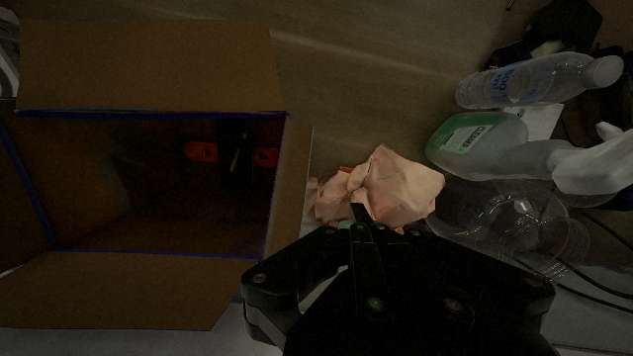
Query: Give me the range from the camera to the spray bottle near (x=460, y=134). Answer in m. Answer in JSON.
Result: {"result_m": 0.347}
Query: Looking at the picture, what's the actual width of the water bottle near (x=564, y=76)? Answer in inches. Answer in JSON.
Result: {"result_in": 2.5}
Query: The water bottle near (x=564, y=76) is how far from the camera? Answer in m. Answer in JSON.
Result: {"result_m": 0.235}
